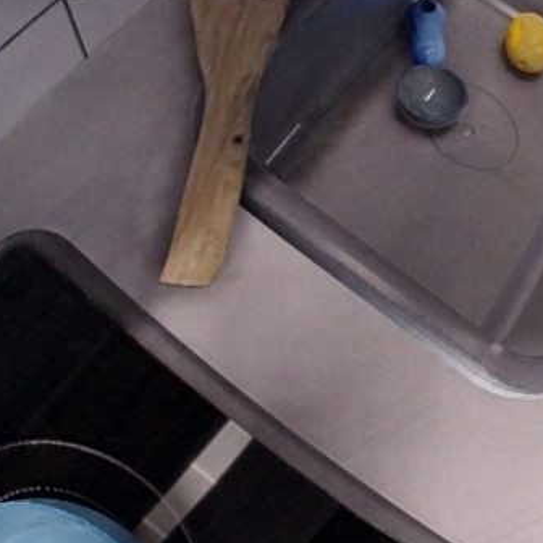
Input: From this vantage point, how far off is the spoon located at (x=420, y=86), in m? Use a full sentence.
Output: Seen from the camera, the spoon located at (x=420, y=86) lies at a depth of 0.254 m.
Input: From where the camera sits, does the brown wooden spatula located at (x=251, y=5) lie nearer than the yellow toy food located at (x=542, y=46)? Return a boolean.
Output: true
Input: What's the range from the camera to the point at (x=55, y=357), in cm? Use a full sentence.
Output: The depth of the point at (x=55, y=357) is 15.8 cm.
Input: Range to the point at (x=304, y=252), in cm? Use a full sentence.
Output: In this image, the depth of the point at (x=304, y=252) is roughly 17.3 cm.
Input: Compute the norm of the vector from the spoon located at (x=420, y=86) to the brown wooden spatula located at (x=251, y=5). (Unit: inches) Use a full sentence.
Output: The distance from the spoon located at (x=420, y=86) to the brown wooden spatula located at (x=251, y=5) is 4.2 in.
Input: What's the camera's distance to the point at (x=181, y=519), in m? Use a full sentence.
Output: The depth of the point at (x=181, y=519) is 0.147 m.
